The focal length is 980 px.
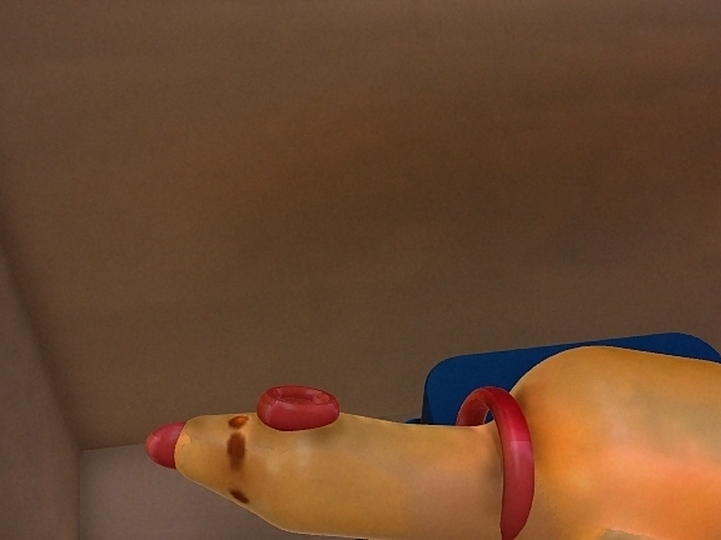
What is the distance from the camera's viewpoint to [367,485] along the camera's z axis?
0.487ft

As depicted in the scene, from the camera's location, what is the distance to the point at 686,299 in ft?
0.804

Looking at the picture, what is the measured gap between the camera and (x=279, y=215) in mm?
202

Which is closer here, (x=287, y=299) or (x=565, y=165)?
(x=565, y=165)

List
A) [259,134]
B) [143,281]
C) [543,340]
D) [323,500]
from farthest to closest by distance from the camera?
[543,340], [143,281], [259,134], [323,500]

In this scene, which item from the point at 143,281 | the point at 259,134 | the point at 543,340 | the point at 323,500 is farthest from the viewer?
the point at 543,340

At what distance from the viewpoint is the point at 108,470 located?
0.244 meters

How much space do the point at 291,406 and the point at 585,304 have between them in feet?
0.376

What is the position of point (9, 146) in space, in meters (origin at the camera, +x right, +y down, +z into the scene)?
(-0.063, -0.022, 0.177)

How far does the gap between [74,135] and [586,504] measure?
0.355 ft

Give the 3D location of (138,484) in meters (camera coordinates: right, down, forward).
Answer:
(-0.055, 0.053, 0.241)

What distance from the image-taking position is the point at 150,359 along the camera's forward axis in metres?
0.229

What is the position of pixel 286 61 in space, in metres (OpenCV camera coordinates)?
(-0.013, -0.036, 0.168)

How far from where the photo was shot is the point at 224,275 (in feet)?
0.703

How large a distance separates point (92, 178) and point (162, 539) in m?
0.093

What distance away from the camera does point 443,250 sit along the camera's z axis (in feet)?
0.722

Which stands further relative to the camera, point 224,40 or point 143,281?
point 143,281

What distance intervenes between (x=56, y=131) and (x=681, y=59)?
114mm

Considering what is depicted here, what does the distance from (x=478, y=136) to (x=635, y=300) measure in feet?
0.258

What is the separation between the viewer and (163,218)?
0.196 metres

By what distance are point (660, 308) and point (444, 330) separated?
0.183 feet

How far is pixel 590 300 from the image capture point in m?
0.240
